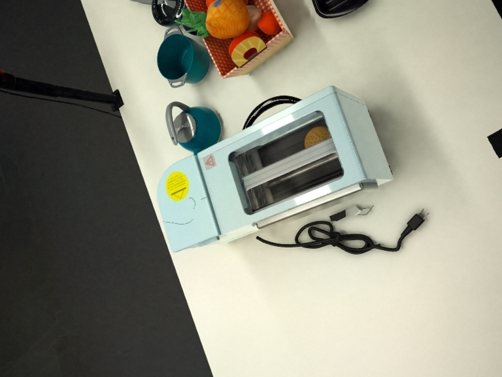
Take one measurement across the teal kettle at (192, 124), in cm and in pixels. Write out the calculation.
Physical size ≈ 11.1 cm
Edge pixels: (188, 151), (196, 106)
Size in the image = sqrt((196 - 188)^2 + (151 - 106)^2) = 46 px
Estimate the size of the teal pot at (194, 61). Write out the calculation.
Physical size ≈ 13.1 cm
Edge pixels: (160, 46), (203, 77)
Size in the image = sqrt((203 - 160)^2 + (77 - 46)^2) = 53 px
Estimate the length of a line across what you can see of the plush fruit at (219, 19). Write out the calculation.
Physical size ≈ 15.9 cm
Edge pixels: (181, 19), (249, 19)
Size in the image = 249 - 181 = 68 px
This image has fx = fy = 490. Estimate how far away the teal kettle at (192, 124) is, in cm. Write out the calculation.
Depth = focal length * physical size / size in the image = 490 * 11.1 / 46 = 118.2 cm
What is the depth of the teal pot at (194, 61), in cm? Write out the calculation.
Depth = focal length * physical size / size in the image = 490 * 13.1 / 53 = 121.1 cm
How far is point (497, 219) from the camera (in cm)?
90.3
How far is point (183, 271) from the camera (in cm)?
128.3
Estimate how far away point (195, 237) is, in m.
0.994
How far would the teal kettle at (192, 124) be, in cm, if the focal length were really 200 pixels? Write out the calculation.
Depth = focal length * physical size / size in the image = 200 * 11.1 / 46 = 48.3 cm
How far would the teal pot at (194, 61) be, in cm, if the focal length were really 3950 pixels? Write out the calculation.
Depth = focal length * physical size / size in the image = 3950 * 13.1 / 53 = 976.3 cm
